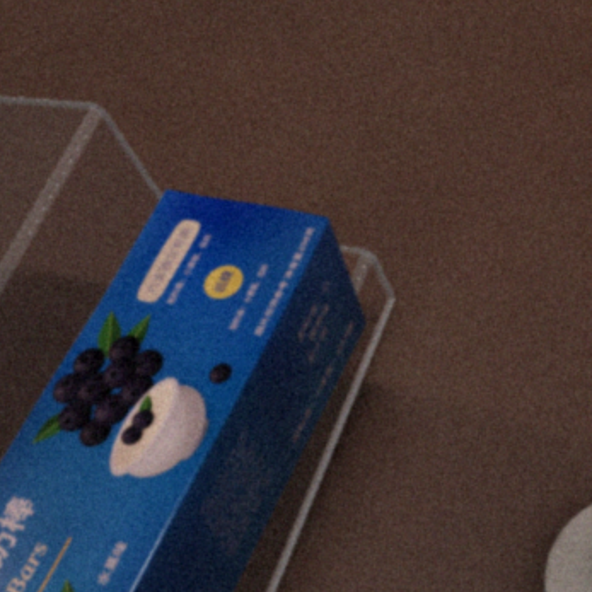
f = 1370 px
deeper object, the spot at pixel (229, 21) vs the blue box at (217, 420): spot at pixel (229, 21)
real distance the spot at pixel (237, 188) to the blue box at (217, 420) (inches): 7.4
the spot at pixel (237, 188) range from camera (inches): 21.9
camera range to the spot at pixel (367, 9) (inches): 23.6
